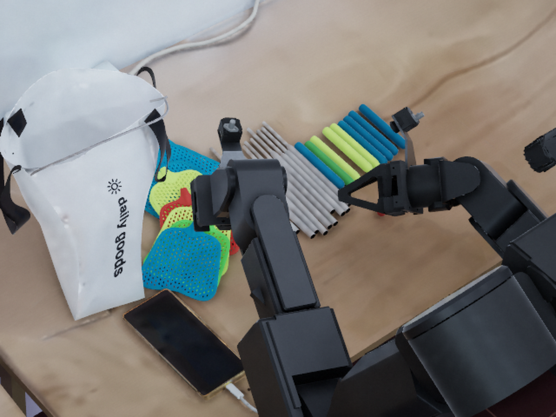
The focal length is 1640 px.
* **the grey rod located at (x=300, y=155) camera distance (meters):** 2.38
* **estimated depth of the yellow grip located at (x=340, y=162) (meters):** 2.37
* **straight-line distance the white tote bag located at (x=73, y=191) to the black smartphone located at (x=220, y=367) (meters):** 0.31
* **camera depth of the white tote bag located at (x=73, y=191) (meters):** 2.00
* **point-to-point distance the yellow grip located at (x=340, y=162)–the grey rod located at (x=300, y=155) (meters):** 0.06
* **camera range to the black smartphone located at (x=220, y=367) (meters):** 2.11
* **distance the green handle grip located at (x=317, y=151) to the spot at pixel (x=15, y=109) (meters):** 0.51
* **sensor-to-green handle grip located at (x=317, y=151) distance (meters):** 2.38
